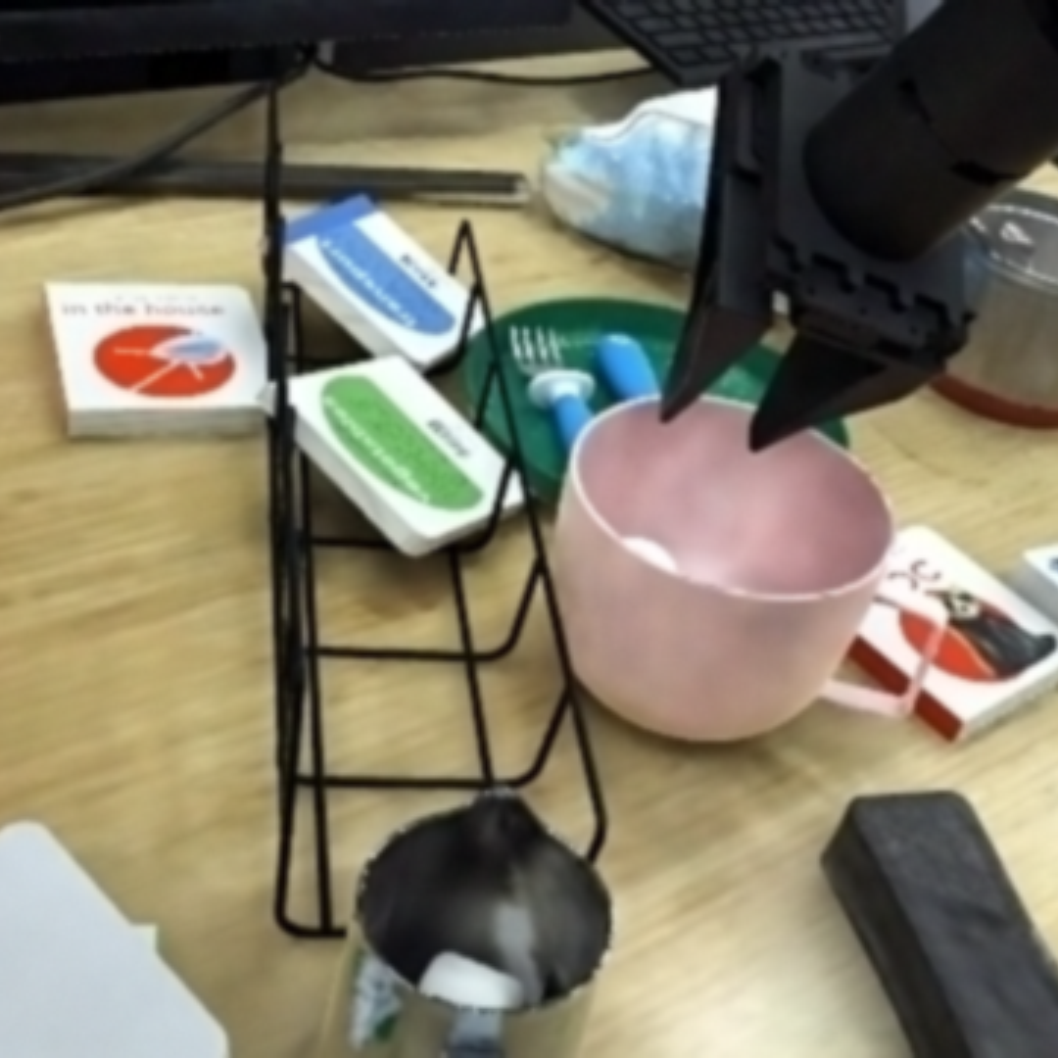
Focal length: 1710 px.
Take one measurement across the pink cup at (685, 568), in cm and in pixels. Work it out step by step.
Actual size ≈ 12.2 cm
Edges: (553, 568), (887, 568)
Size in the image = 887 - 553 = 334 px
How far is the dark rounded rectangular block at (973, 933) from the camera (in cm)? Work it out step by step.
Actual size ≈ 5.6 cm
Edges: (881, 985), (1023, 905)
Size in the image = √((1023 - 881)² + (985 - 905)²) = 163 px
Depth = focal length × actual size / size in the image = 1710 × 5.6 / 163 = 58.7 cm
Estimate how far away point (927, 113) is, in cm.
50.5
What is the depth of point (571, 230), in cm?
96.5
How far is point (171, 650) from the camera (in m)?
0.624
